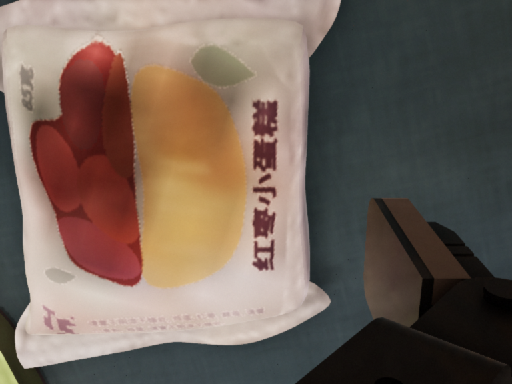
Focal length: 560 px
point (x=29, y=219) left or right of hand	left
depth at point (x=29, y=219)	15 cm
jaw tips to point (x=41, y=39) forward along the gripper's pointing direction	3 cm
in-plane offset from the tool axis to point (x=41, y=39)	left by 3 cm / up by 4 cm
jaw tip to point (x=177, y=17) distance	6 cm
